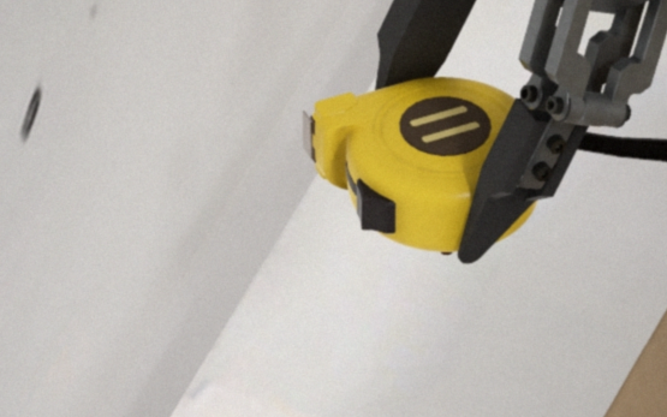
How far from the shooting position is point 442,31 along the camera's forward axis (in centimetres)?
87.5

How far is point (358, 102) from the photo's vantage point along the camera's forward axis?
2.848 ft

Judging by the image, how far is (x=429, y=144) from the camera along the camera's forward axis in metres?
0.849

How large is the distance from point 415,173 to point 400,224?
0.017m

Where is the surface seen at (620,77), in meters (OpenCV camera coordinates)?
(0.084, -0.038, 0.804)

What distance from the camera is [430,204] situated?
83.8cm

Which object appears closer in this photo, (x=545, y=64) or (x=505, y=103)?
(x=545, y=64)

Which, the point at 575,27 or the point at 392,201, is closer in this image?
the point at 575,27

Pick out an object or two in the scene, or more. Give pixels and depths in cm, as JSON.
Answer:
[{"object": "yellow tape measure", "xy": [411, 129], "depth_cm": 85.5}]

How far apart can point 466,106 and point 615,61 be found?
2.49 inches

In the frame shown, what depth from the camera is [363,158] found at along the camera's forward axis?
850mm

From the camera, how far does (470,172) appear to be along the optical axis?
2.761 ft

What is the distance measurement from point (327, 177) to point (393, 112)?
0.031m

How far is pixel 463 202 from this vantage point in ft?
2.748

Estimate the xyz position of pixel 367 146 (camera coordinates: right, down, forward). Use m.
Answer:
(0.010, -0.019, 0.853)

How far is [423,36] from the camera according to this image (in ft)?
2.864

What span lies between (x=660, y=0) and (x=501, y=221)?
0.286ft
